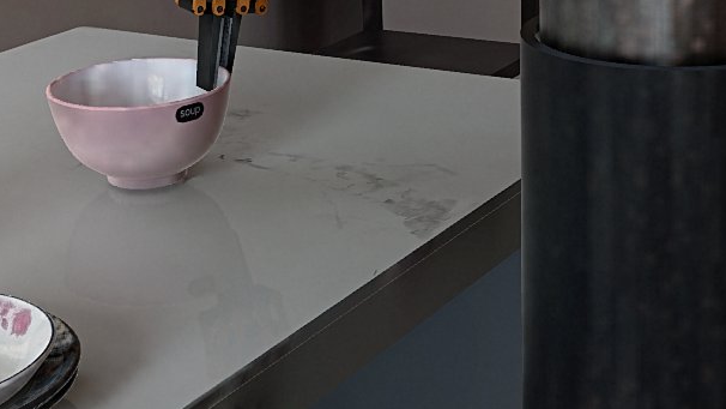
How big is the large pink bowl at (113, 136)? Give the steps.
Actual size ≈ 13.4 cm
Edge pixels: (56, 123), (224, 123)
Size in the image = 224 − 56 = 168 px
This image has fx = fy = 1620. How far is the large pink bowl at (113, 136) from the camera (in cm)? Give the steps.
Depth = focal length × actual size ÷ size in the image = 1620 × 13.4 ÷ 168 = 129.2 cm
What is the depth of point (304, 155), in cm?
141.0
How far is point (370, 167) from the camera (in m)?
1.373
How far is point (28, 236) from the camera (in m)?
1.239
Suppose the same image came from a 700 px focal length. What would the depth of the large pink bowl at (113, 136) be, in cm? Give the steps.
Depth = focal length × actual size ÷ size in the image = 700 × 13.4 ÷ 168 = 55.8 cm
